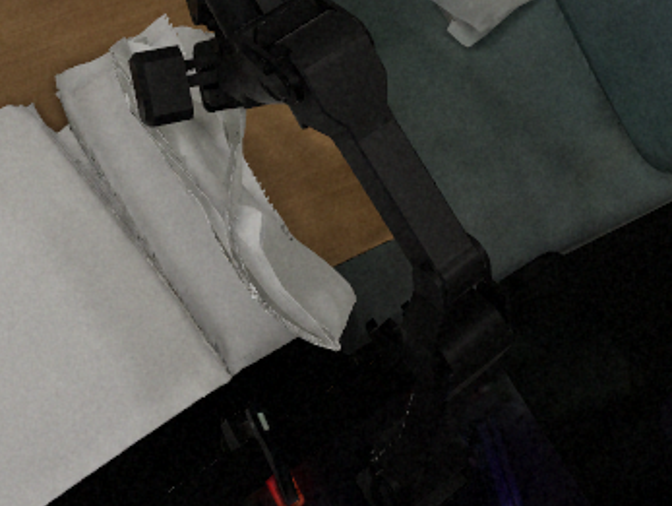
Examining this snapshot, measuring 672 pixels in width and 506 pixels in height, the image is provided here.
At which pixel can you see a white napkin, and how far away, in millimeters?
[479, 6], 2155 millimeters

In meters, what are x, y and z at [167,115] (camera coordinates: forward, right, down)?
(1.316, -0.136, -0.111)

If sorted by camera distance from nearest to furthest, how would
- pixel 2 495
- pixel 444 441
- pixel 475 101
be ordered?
pixel 444 441, pixel 2 495, pixel 475 101

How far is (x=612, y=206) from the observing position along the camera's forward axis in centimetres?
216.8

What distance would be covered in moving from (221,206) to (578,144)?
33.17 inches

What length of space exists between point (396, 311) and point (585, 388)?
400mm

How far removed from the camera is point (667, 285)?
271.5 cm

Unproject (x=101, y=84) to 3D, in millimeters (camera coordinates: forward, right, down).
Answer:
(1659, -238, -172)

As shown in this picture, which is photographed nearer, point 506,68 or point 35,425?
point 35,425

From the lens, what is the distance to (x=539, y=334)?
67.37 inches

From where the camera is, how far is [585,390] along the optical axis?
1.71m

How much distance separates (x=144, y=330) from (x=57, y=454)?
0.494ft

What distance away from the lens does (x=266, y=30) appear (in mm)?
1200

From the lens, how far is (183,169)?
1435 mm

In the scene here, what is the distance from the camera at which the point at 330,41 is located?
46.06 inches

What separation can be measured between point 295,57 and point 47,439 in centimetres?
62.2

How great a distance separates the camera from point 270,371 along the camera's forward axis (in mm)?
2491

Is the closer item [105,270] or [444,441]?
[444,441]
